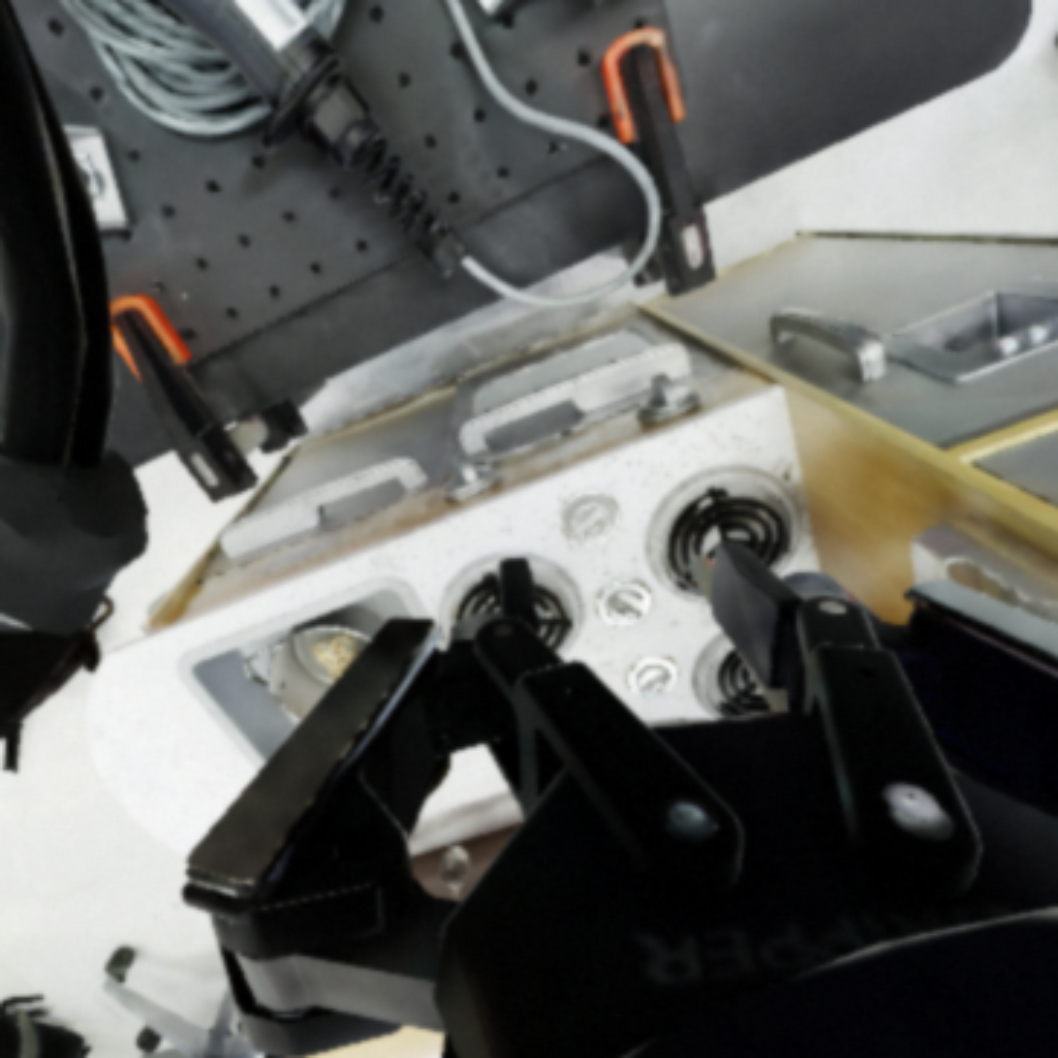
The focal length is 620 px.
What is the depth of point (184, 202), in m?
0.292
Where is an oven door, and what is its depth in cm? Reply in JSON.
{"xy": [542, 402], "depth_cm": 62.5}
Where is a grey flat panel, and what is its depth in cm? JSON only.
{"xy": [975, 312], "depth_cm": 49.4}
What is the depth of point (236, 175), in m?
0.288
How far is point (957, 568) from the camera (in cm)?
34.3
